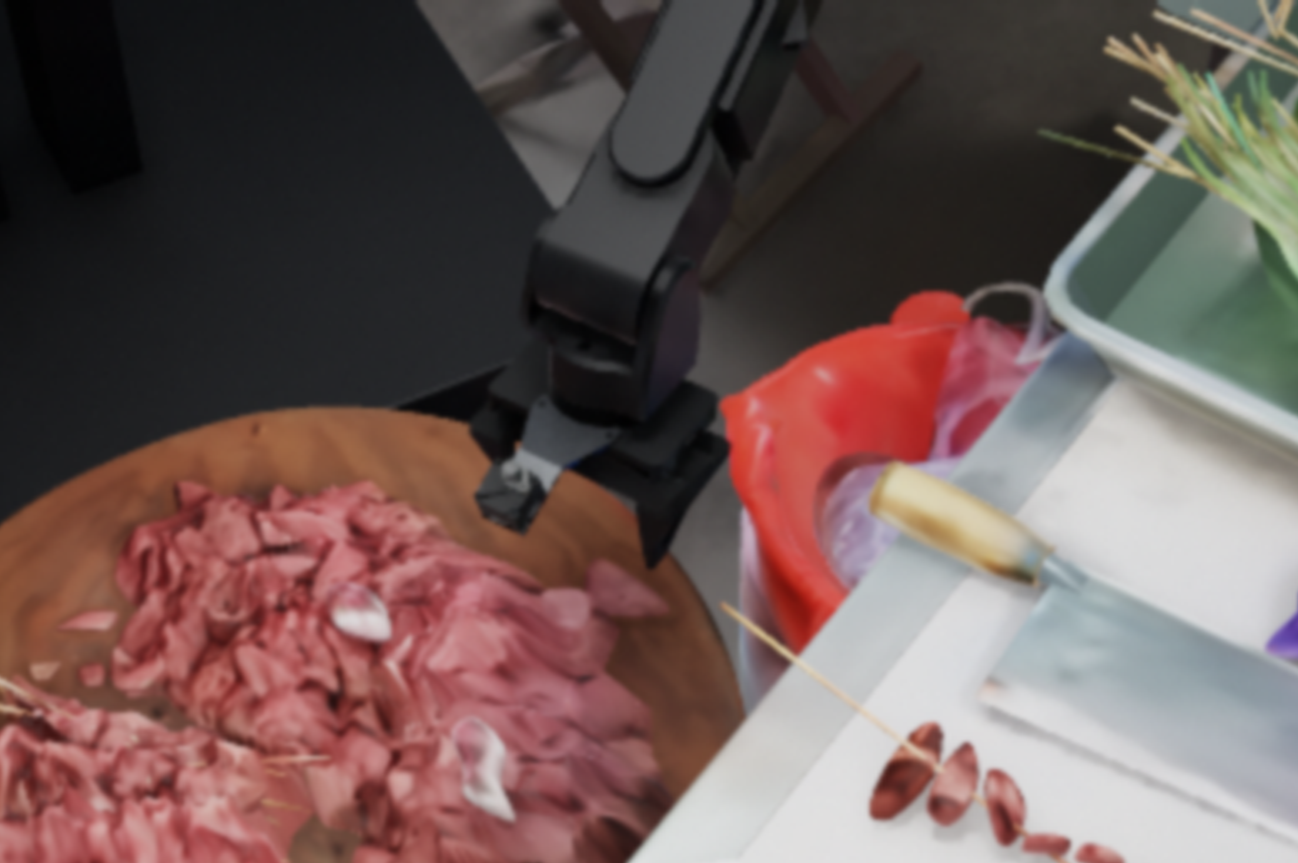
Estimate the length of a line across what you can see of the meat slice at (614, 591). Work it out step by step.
Physical size ≈ 4.9 cm
Endpoints: (585, 577), (661, 615)
Size in pixels = sqrt((661 - 585)^2 + (615 - 577)^2) = 85 px
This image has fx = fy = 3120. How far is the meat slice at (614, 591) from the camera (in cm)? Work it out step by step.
Depth = focal length * physical size / size in pixels = 3120 * 4.9 / 85 = 179.9 cm
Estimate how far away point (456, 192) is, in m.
2.075
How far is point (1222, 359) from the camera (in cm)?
165.1
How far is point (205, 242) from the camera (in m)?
2.050
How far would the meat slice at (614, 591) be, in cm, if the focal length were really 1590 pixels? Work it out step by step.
Depth = focal length * physical size / size in pixels = 1590 * 4.9 / 85 = 91.7 cm
